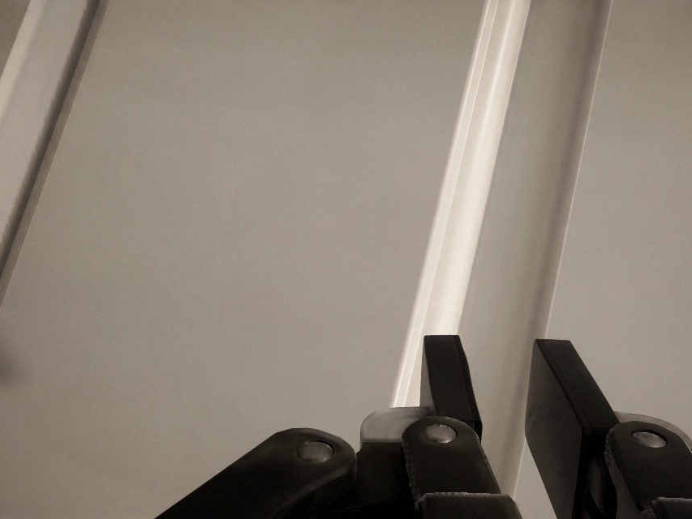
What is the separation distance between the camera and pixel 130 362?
0.338 m

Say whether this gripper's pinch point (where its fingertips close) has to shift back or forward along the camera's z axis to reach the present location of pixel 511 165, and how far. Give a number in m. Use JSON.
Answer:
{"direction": "forward", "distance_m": 0.151}

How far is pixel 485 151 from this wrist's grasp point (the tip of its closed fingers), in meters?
0.168

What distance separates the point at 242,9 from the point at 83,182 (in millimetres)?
101

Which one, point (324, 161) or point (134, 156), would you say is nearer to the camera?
point (324, 161)

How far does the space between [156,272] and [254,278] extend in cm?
4.3

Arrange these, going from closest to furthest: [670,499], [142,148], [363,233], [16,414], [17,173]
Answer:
[670,499], [363,233], [16,414], [142,148], [17,173]

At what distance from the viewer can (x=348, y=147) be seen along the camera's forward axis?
33.7 centimetres

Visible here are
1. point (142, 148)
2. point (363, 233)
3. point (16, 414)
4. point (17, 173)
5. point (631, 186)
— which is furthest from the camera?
point (17, 173)

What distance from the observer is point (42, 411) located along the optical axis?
34.3 centimetres

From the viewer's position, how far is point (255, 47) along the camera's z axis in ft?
1.203

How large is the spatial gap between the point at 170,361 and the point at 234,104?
109 millimetres

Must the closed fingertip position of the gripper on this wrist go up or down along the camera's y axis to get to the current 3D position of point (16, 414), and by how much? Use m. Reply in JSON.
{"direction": "down", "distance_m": 0.037}

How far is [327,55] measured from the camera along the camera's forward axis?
0.354 meters

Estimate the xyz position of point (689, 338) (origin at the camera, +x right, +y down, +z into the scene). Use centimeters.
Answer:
(11.0, 2.5, 27.9)

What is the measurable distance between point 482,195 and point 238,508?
0.757 ft

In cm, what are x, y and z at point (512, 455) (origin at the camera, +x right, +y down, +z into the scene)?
(5.5, 6.4, 28.7)

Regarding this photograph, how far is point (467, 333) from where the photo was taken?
31.0 cm

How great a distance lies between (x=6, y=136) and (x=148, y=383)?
15.3cm

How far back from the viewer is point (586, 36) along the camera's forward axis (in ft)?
1.076

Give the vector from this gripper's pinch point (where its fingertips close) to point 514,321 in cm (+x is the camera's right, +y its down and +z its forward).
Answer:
(2.9, -0.3, 13.0)

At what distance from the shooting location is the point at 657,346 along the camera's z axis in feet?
0.924

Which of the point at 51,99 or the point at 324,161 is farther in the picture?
the point at 51,99

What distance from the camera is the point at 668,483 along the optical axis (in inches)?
4.58

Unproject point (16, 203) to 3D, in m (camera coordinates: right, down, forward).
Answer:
(-0.149, -0.025, 0.396)

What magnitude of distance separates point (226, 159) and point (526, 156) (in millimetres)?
119

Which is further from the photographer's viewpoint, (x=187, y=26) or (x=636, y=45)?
(x=187, y=26)
